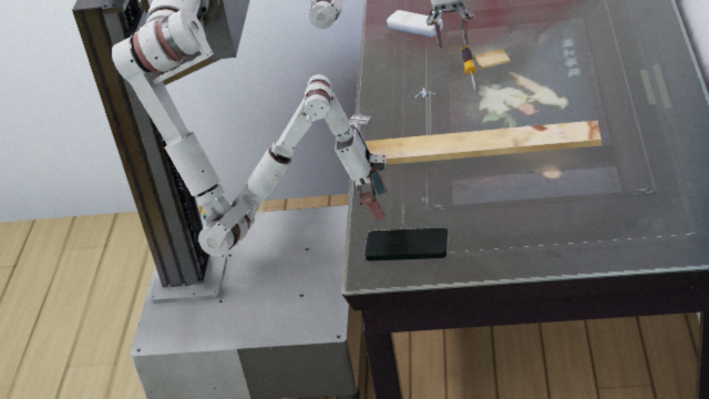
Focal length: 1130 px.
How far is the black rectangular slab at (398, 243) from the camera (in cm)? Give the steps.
Actual size ≈ 17.4 cm
Edges: (365, 245), (447, 242)
Apparent size = √((447 - 365)² + (245 - 242)²) = 82 px
Distance = focal length × actual size / apparent size = 1130 × 17.4 / 82 = 239.8 cm
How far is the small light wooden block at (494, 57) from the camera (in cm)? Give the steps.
Actual size ≈ 7.8 cm
Edges: (477, 62), (506, 55)
Apparent size = √((506 - 477)² + (62 - 55)²) = 30 px
Distance = focal length × actual size / apparent size = 1130 × 7.8 / 30 = 293.8 cm
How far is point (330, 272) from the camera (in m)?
3.05
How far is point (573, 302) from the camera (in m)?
2.35
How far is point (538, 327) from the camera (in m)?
3.34
